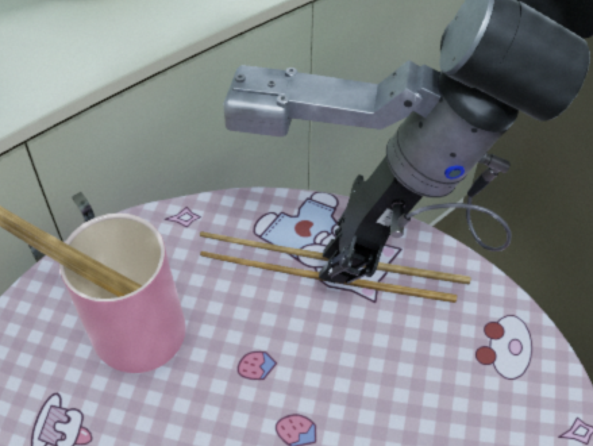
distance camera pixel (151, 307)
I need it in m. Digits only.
0.525
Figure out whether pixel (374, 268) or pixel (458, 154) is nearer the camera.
pixel (458, 154)
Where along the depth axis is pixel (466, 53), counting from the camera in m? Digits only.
0.372
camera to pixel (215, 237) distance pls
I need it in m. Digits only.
0.669
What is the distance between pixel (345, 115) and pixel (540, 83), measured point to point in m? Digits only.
0.127
